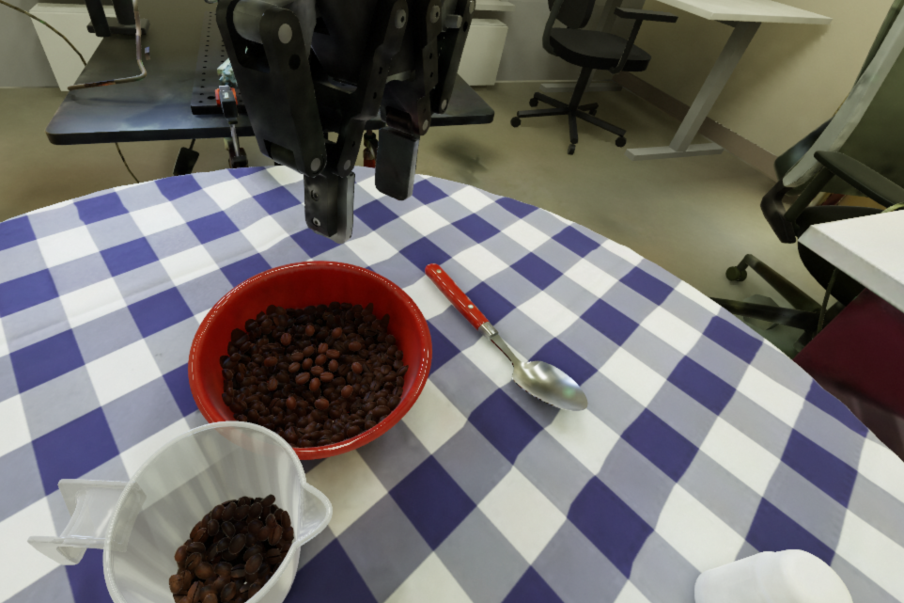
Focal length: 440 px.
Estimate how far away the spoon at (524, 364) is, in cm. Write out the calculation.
Physical size ≈ 14.7 cm
Endpoints: (445, 297), (578, 410)
Size in the image = √((578 − 445)² + (410 − 297)²) = 175 px
Depth = focal length × physical size / size in the image = 440 × 14.7 / 175 = 37.0 cm
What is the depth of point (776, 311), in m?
1.318
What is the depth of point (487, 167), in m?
2.112
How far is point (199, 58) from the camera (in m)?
0.705
